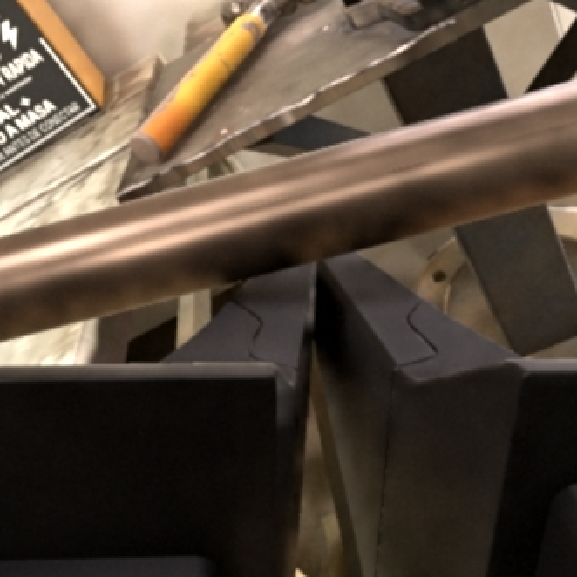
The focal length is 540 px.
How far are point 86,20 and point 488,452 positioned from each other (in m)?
1.002

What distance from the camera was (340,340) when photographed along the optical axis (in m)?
0.082

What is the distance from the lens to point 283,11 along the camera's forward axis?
1.360 feet

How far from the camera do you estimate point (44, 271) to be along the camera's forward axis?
2.80 inches

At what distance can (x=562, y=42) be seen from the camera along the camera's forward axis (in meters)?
0.468

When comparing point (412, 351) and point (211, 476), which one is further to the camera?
point (412, 351)

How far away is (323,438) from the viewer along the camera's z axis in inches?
34.51

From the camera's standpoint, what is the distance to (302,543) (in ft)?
3.897

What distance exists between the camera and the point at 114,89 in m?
0.829

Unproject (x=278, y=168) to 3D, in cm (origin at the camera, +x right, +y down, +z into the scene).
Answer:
(-0.1, -1.6, 6.9)

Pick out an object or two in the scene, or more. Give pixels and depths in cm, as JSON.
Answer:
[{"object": "yellow handled hammer", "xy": [154, 142], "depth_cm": 32.7}]

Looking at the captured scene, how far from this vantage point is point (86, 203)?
532 mm

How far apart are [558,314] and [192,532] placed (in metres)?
0.915

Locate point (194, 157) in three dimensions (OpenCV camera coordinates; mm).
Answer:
(-58, -81, 320)
